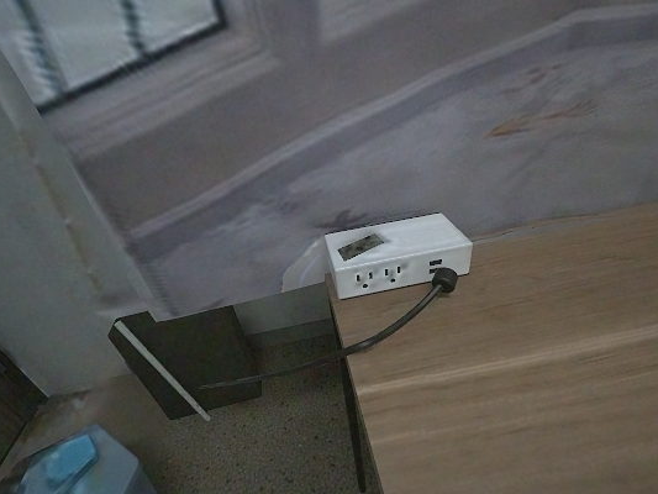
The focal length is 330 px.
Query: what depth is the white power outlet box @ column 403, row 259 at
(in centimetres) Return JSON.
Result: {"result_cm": 32.2}
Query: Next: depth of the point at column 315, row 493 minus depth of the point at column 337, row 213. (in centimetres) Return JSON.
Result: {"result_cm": 56.5}
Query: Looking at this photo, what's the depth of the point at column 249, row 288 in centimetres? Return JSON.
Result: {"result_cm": 38.1}
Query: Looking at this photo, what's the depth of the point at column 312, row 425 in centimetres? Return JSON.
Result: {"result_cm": 109.5}
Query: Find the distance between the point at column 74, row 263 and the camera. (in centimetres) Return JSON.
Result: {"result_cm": 106.7}
